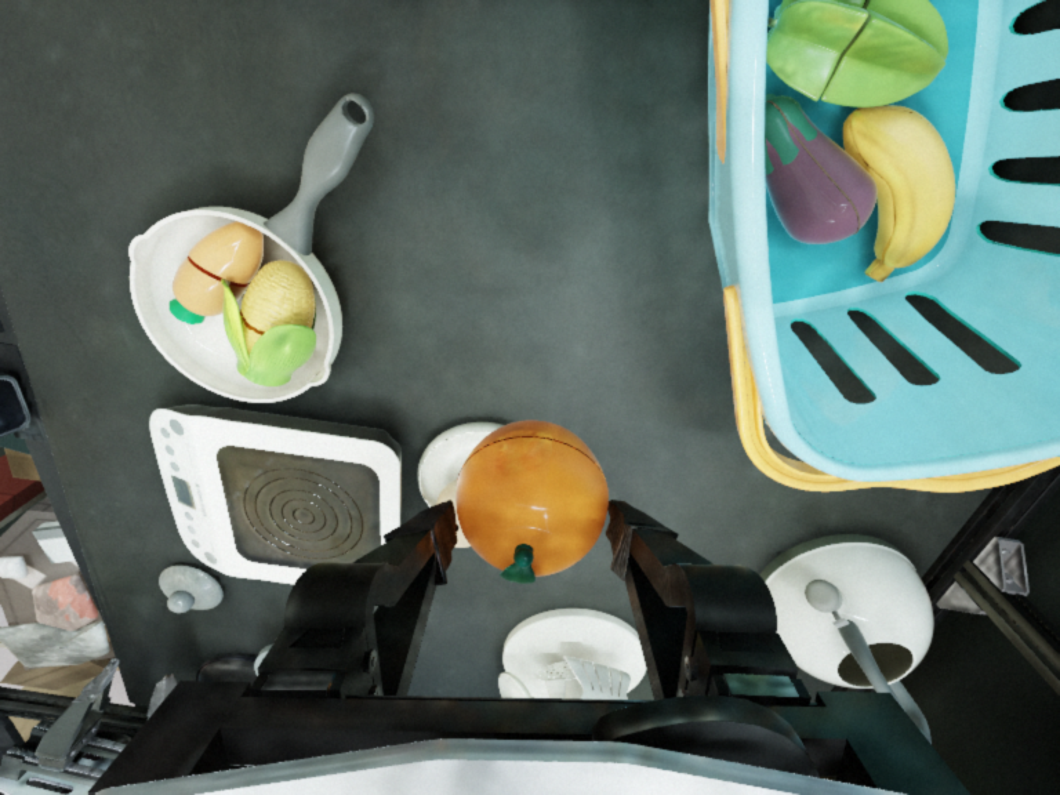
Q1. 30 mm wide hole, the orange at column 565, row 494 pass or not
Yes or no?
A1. no

